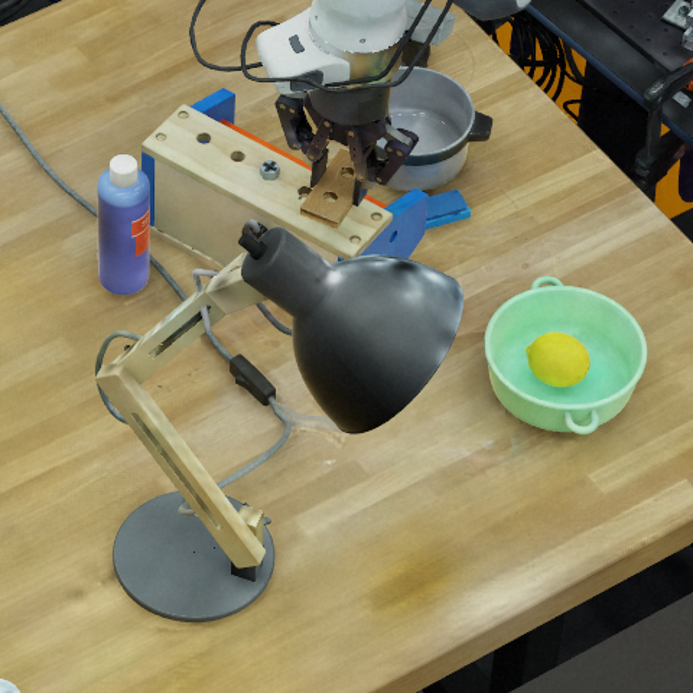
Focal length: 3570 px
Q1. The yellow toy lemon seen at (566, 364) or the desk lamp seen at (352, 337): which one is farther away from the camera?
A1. the yellow toy lemon

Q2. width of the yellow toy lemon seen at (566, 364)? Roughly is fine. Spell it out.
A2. six centimetres

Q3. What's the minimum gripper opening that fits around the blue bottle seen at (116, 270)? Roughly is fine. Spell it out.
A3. five centimetres

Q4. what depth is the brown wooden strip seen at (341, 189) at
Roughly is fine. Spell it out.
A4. three hundred thirty-eight centimetres

